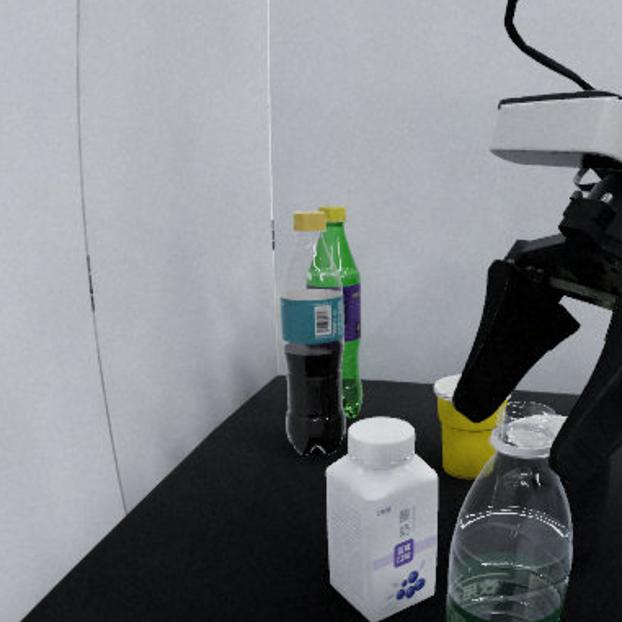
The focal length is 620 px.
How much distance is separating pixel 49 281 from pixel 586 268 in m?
0.36

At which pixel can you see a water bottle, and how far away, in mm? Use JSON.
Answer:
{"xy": [511, 550], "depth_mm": 241}

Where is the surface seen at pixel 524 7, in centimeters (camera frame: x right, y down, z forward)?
(26.4, -40.4, 70.9)

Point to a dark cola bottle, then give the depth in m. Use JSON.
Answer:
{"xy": [312, 265], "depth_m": 0.578}

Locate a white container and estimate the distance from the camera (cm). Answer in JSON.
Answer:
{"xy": [402, 515], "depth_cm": 35.4}

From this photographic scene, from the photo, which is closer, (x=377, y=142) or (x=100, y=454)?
(x=100, y=454)

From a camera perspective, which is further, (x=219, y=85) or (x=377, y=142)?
(x=377, y=142)

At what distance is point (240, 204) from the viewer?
751mm

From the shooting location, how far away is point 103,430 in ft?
1.63

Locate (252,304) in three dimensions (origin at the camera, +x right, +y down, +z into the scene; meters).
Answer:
(-0.076, -0.009, 0.797)

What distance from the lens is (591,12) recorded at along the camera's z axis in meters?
0.69

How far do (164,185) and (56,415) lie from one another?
24.9cm

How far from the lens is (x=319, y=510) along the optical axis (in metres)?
0.51

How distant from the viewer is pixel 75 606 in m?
0.38

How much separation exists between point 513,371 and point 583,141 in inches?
5.11

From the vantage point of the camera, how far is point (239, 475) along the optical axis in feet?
1.91

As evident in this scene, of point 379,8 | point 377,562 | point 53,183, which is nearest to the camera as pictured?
point 377,562

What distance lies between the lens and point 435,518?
0.37 m

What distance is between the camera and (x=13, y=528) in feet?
1.26

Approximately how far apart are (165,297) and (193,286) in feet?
0.19
